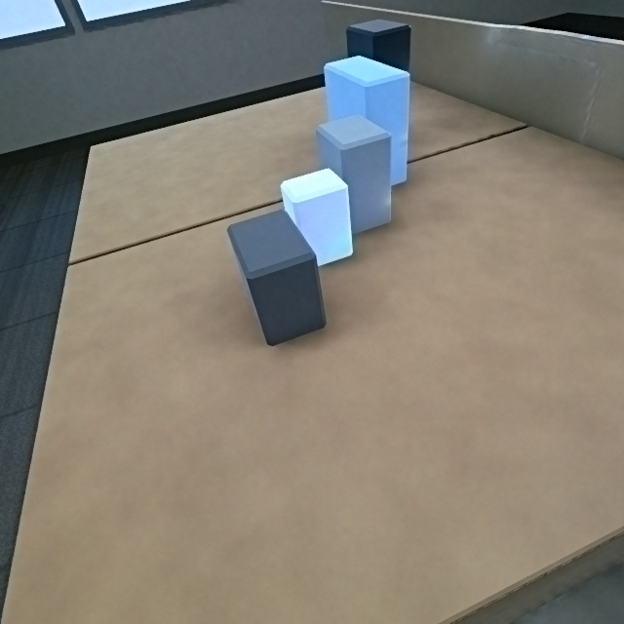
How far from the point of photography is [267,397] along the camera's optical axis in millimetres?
161

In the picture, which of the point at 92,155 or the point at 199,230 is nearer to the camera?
the point at 199,230

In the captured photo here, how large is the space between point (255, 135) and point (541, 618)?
1.489 ft

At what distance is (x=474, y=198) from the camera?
0.250 m

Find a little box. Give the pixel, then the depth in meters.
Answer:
[297, 303], 0.170 meters

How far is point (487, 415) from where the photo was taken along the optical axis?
14.3cm

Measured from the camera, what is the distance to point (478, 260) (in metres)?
0.206

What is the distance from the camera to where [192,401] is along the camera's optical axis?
165 millimetres

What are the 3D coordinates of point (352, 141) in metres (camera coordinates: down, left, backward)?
(-0.089, -0.021, -0.204)

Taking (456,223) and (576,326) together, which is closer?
(576,326)

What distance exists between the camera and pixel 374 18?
1.524 feet

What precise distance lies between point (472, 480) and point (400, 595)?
0.136ft

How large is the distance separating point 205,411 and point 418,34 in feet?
1.430

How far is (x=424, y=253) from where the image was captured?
0.711 feet

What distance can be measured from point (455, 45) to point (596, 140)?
167 mm

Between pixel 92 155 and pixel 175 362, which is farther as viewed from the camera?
pixel 92 155

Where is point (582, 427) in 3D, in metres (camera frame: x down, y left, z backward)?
(0.040, -0.094, -0.135)

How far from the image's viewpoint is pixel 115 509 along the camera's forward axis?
0.136 meters
